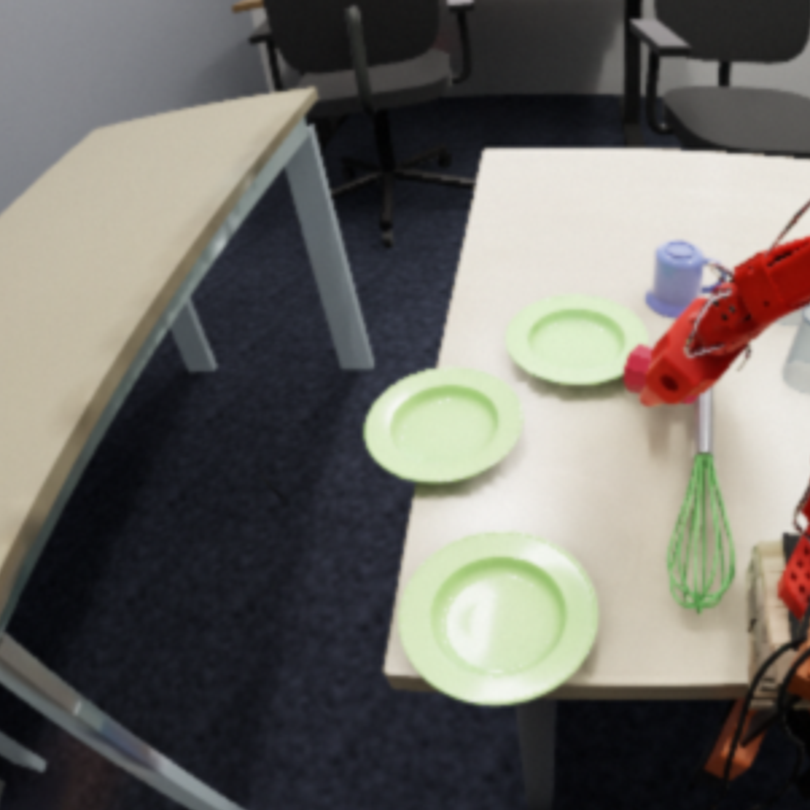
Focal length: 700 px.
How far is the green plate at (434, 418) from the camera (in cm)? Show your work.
Real size ≈ 12.6 cm
Edges: (366, 423), (524, 423)
Size in the image = 524 - 366 = 158 px
Distance from the camera = focal length × real size / size in the image = 700 × 12.6 / 158 = 55.8 cm
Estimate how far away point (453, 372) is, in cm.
59.0
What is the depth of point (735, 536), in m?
0.476
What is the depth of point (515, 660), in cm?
42.9
